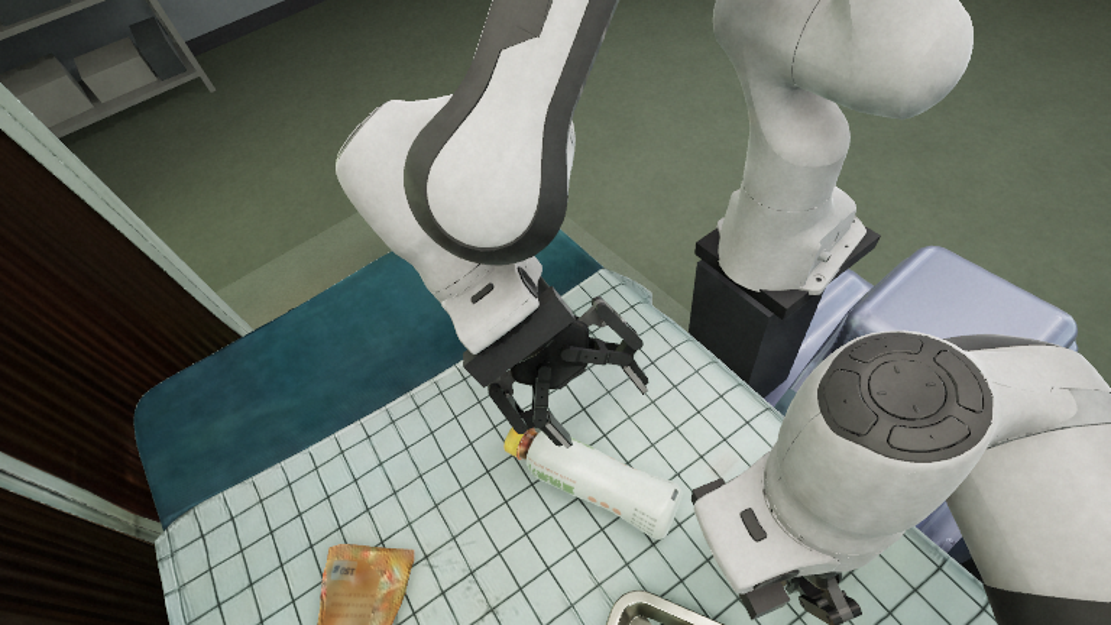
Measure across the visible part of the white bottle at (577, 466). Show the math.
True size ≈ 19.5 cm
Opposite edges: (520, 438), (675, 516)
Size in the image = √((675 - 520)² + (516 - 438)²) = 174 px
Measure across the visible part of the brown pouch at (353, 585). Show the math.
True size ≈ 9.6 cm
Opposite edges: (321, 583), (406, 590)
Size in the image = √((406 - 321)² + (590 - 583)²) = 85 px
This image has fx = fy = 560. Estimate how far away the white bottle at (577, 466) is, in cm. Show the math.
Distance from the camera = focal length × true size / size in the image = 560 × 19.5 / 174 = 62.8 cm
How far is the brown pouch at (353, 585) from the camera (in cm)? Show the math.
Distance from the camera = focal length × true size / size in the image = 560 × 9.6 / 85 = 63.2 cm
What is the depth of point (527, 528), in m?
0.65
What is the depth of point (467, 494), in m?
0.68
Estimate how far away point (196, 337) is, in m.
1.32
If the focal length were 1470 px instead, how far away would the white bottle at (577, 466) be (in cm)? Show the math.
Distance from the camera = focal length × true size / size in the image = 1470 × 19.5 / 174 = 164.7 cm
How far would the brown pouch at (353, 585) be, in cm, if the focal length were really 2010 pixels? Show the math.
Distance from the camera = focal length × true size / size in the image = 2010 × 9.6 / 85 = 227.0 cm
